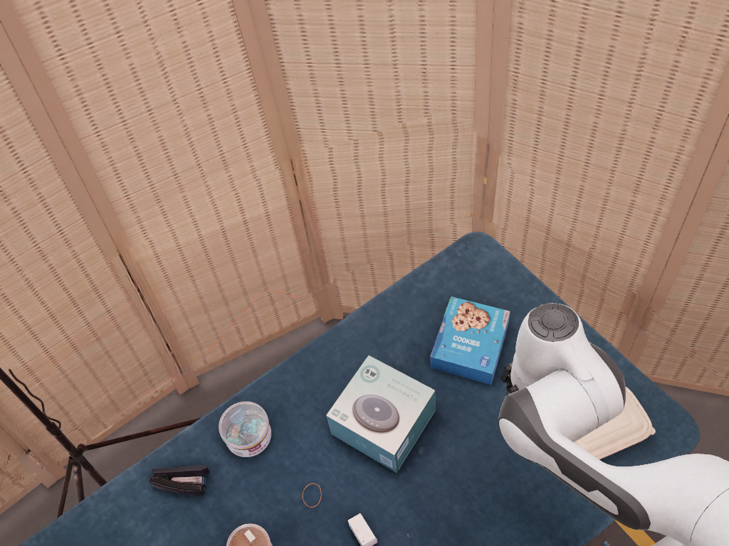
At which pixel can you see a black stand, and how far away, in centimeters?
[77, 453], 187.7 centimeters

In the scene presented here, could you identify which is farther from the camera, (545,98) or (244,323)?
(244,323)

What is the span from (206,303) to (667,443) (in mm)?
1281

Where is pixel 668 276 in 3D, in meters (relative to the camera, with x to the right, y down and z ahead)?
(0.751, 0.010, 2.086)

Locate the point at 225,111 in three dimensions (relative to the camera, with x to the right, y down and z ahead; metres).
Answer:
(-0.312, -0.361, 1.889)

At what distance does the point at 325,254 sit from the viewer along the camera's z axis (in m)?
2.450

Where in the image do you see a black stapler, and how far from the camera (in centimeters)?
(195, 490), 169.9 centimeters

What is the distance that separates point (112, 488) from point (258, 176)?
0.813m

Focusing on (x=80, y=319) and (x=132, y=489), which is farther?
(x=80, y=319)

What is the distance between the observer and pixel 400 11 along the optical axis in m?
1.693

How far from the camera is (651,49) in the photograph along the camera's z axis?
1585mm

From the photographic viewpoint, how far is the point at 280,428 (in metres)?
1.793

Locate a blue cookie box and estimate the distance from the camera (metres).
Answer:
(463,345), 1.814 metres

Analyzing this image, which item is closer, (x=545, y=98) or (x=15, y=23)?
(x=15, y=23)

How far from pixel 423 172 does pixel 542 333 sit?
1.011m

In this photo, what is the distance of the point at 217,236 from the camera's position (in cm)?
219.0

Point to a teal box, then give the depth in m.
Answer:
(396, 418), 1.686 m

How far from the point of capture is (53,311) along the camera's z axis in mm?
2040

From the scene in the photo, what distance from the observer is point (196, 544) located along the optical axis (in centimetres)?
166.7

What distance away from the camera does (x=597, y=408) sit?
1.136 m

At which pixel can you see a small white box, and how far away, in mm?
[362, 527], 1633 mm

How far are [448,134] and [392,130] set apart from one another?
0.429 feet
